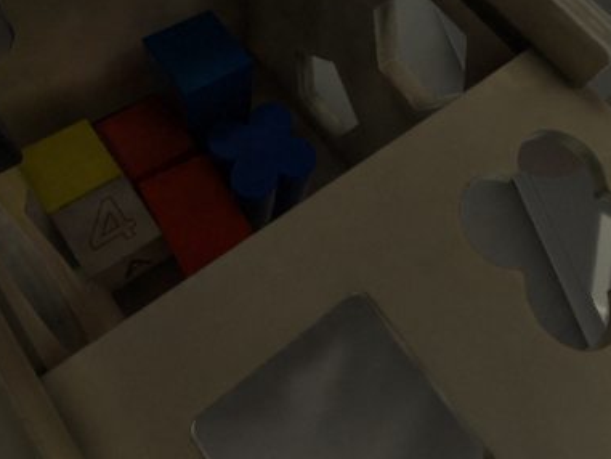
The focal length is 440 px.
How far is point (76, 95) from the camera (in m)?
0.188
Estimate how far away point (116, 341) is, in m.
0.069
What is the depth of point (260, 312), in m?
0.074
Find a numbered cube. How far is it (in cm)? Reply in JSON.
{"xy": [116, 239], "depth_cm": 16.1}
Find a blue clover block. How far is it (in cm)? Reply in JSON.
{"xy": [257, 148], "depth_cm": 17.2}
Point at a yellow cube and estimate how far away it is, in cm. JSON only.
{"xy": [82, 164], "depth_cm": 16.9}
